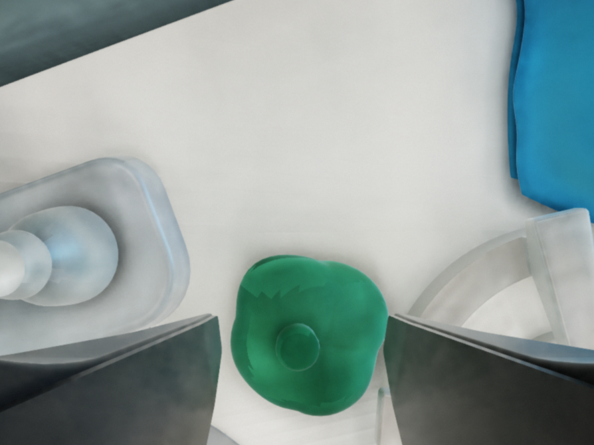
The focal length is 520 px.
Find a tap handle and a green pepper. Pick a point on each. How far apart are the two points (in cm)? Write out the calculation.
Tap handle: at (20, 266), depth ≈ 12.2 cm
Green pepper: at (337, 316), depth ≈ 15.3 cm
Difference in the image plane ≈ 7.8 cm
Depth difference = 15.3 − 12.2 = 3.1 cm
Distance = √(difference in the image plane² + depth difference²) = √(7.8² + 3.1²) = 8.4 cm
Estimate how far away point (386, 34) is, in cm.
18.0
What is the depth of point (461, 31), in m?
0.180
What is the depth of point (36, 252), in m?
0.126
